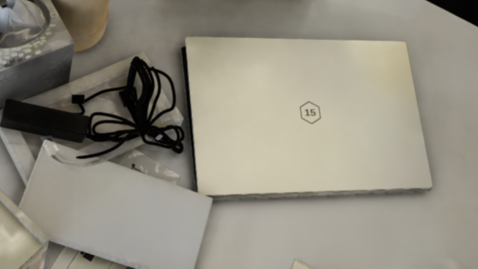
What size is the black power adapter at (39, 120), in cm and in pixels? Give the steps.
True size: about 10.6 cm
Edges: (1, 112), (87, 130)
Size in pixels = sqrt((87 - 1)^2 + (130 - 112)^2) = 88 px
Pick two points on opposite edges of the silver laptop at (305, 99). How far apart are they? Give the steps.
True size: about 22.9 cm
Edges: (303, 39), (309, 196)
Size in pixels = sqrt((309 - 303)^2 + (196 - 39)^2) = 157 px
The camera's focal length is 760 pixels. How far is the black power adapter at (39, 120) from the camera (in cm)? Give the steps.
Distance from the camera = focal length * true size / size in pixels = 760 * 10.6 / 88 = 91.5 cm
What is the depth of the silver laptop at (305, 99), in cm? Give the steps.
Distance from the camera = focal length * true size / size in pixels = 760 * 22.9 / 157 = 110.9 cm
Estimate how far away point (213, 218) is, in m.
0.998
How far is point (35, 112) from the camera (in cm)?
94.4
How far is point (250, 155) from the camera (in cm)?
102.5
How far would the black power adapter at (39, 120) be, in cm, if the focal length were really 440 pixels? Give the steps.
Distance from the camera = focal length * true size / size in pixels = 440 * 10.6 / 88 = 53.0 cm
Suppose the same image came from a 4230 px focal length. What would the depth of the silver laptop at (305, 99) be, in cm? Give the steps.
Distance from the camera = focal length * true size / size in pixels = 4230 * 22.9 / 157 = 617.0 cm
